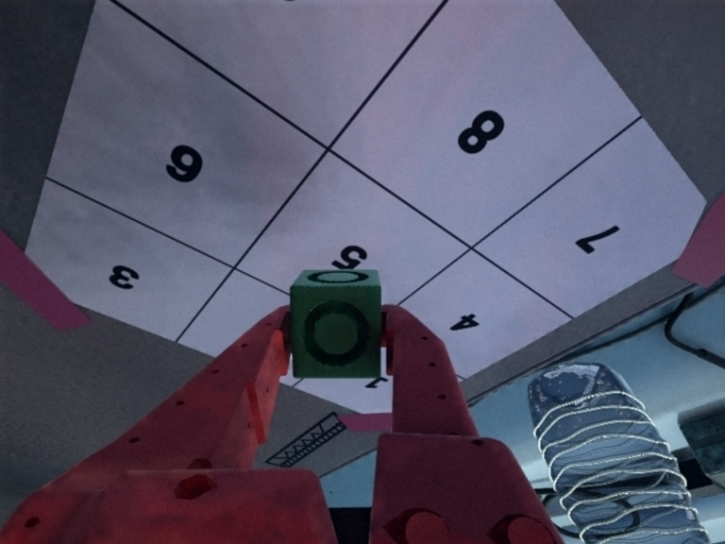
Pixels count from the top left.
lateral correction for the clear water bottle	0.139 metres right
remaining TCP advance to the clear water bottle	0.040 metres
